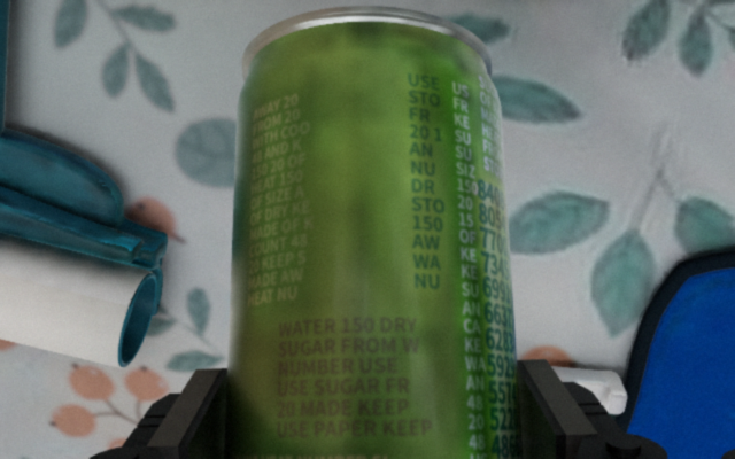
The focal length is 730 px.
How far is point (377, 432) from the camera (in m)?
0.116
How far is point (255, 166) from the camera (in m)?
0.138
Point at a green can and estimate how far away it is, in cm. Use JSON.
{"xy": [361, 365], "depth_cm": 11.8}
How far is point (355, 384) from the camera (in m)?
0.118
